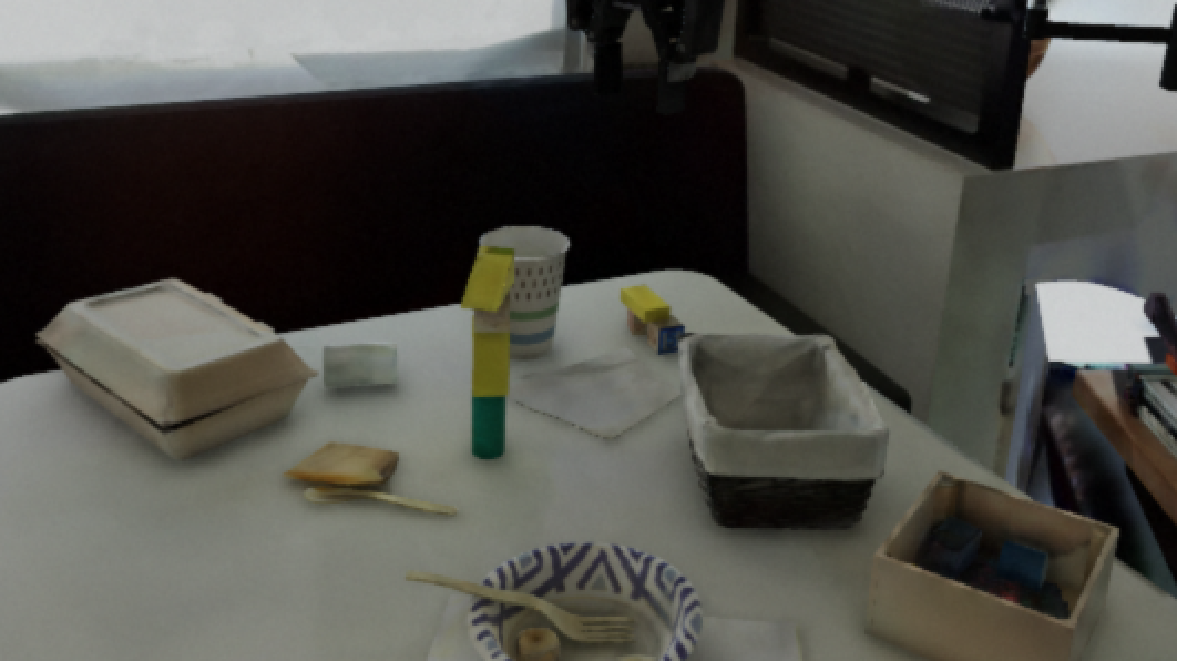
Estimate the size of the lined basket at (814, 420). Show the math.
Real span ~ 15.9 cm
Edges: (687, 431), (888, 431)
Span in pixels = 888 - 687 = 201 px
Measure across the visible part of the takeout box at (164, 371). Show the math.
Real span ~ 13.6 cm
Edges: (126, 422), (219, 298)
Span in pixels = sqrt((219 - 126)**2 + (422 - 298)**2) = 155 px
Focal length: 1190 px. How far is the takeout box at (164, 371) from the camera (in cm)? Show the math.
Depth = focal length * real span / span in pixels = 1190 * 13.6 / 155 = 104.4 cm
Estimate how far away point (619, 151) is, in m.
1.929
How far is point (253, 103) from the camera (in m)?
1.690
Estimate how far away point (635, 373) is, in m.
1.162
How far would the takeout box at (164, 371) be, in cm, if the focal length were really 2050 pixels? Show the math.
Depth = focal length * real span / span in pixels = 2050 * 13.6 / 155 = 179.9 cm
